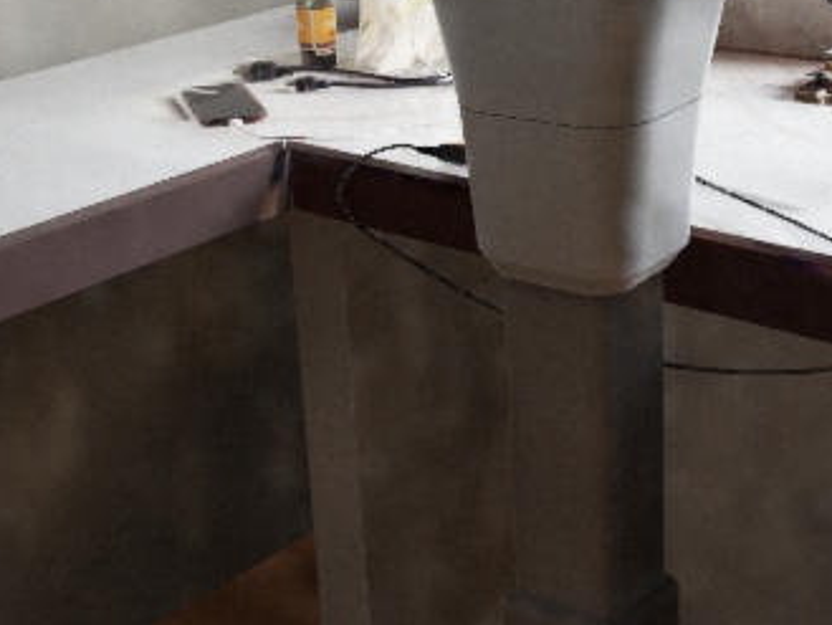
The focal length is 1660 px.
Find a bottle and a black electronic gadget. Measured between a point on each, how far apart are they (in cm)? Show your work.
Bottle: pixel (314, 8), depth ≈ 207.7 cm
Black electronic gadget: pixel (241, 102), depth ≈ 194.5 cm
Offset across the image ≈ 15.1 cm
Depth offset = 207.7 - 194.5 = 13.2 cm
Distance = √(offset across the image² + depth offset²) = √(15.1² + 13.2²) = 20.1 cm
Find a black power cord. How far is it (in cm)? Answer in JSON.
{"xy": [256, 74], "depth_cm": 205.9}
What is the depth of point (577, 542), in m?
1.37
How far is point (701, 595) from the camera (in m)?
2.41
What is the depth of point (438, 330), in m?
2.13
